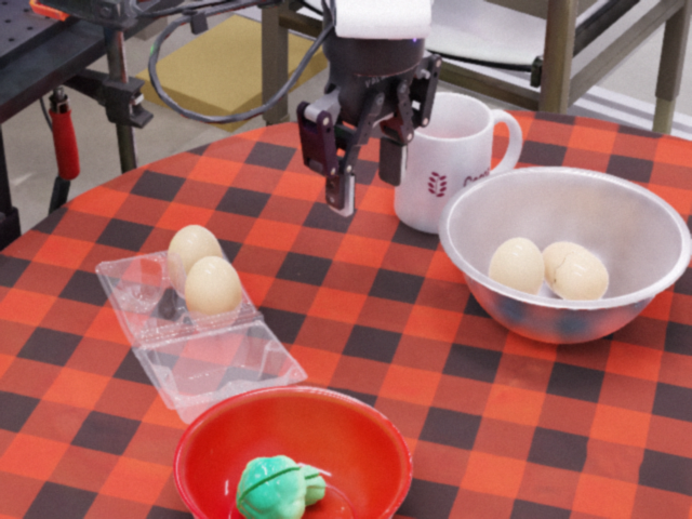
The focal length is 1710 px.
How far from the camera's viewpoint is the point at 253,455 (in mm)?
1226

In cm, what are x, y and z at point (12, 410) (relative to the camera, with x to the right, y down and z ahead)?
(-25.0, 11.3, 128.3)

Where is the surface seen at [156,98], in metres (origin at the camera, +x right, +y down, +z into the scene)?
(-0.344, -0.291, 3.101)

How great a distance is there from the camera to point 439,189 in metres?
1.457

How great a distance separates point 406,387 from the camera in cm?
131.6

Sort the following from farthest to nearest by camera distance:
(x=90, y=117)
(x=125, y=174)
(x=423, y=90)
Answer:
(x=90, y=117)
(x=125, y=174)
(x=423, y=90)

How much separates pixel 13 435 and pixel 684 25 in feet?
5.830

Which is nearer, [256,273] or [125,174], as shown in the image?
[256,273]

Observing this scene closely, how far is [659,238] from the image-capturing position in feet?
4.558

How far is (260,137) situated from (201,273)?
315mm

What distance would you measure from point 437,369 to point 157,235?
29.4cm

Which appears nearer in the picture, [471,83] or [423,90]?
[423,90]

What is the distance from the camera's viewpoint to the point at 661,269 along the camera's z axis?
137.3cm

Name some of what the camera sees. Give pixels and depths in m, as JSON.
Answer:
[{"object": "egg", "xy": [224, 285], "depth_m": 1.325}, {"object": "green toy vegetable", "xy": [293, 489], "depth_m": 1.155}]

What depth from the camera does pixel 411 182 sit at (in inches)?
57.72

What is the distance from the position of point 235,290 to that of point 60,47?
34.0 cm

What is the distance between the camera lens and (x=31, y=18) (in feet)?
5.087

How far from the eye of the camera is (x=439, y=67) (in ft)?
4.267
